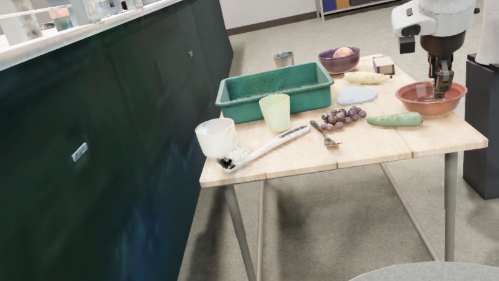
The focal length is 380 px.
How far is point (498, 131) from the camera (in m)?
1.142
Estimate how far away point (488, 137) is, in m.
1.151
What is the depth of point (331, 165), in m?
0.783
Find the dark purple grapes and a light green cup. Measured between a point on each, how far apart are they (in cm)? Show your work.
Dark purple grapes: pixel (333, 118), depth ≈ 91.4 cm
Light green cup: pixel (278, 116), depth ≈ 95.1 cm
Gap in the image plane ≈ 13.1 cm
Depth gap = 95.1 - 91.4 = 3.7 cm
Distance = sqrt(gap in the image plane^2 + depth gap^2) = sqrt(13.1^2 + 3.7^2) = 13.6 cm
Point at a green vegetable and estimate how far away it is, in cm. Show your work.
Pixel: (409, 117)
Edges: (366, 119), (423, 119)
Size in pixels = 423 - 366 = 57 px
Actual size ≈ 12.5 cm
Depth = focal length * actual size / size in pixels = 380 * 12.5 / 57 = 83.3 cm
